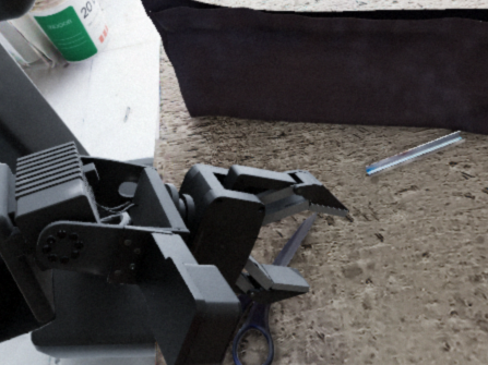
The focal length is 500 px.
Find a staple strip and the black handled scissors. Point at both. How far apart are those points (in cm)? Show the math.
Staple strip: pixel (427, 150), depth ≈ 61.2 cm
Black handled scissors: pixel (262, 314), depth ≈ 54.7 cm
Offset across the image ≈ 27.8 cm
Depth offset = 61.2 − 54.7 = 6.5 cm
Total distance = √(offset across the image² + depth offset²) = √(27.8² + 6.5²) = 28.5 cm
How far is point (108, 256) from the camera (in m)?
0.302
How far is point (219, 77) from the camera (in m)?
0.647
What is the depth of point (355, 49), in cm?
54.3
